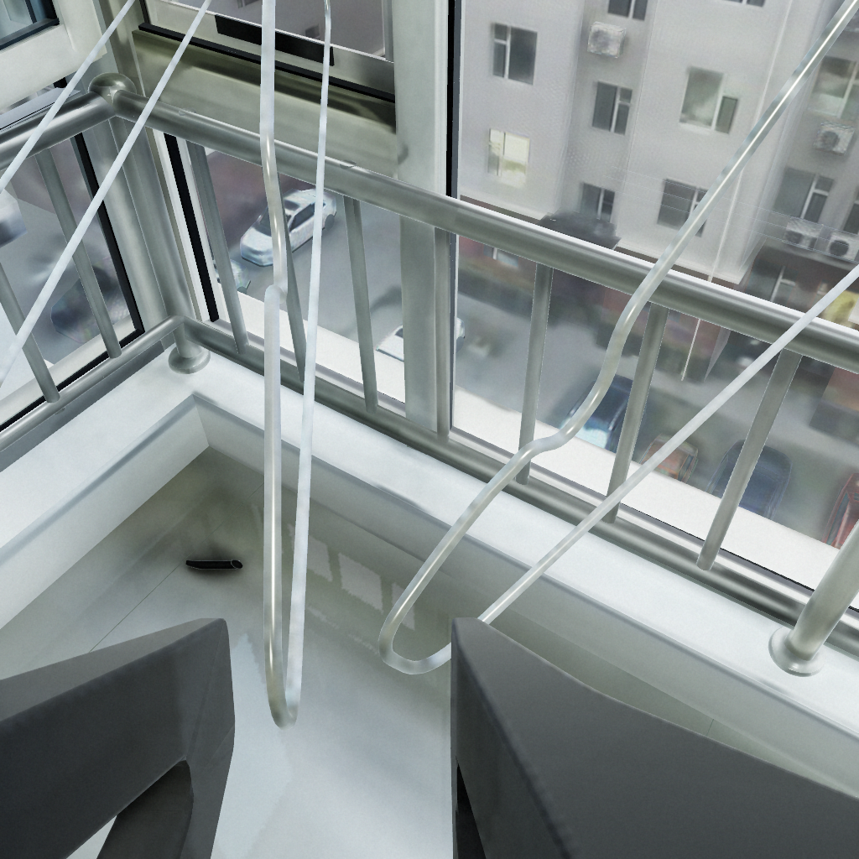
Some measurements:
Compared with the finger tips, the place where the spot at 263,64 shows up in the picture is higher.
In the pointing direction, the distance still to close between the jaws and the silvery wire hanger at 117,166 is 233 mm.
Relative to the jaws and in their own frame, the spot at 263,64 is 25 mm left, 73 mm up and 106 mm forward.
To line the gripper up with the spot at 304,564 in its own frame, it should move 17 mm left and 25 mm down.
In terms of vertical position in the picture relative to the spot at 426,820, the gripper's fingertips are further up.
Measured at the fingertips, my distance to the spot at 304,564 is 84 mm.
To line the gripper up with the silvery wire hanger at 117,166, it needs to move 103 mm left.
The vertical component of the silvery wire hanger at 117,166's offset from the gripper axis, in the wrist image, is 58 mm up.
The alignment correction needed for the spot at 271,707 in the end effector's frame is 15 mm left and 28 mm down.
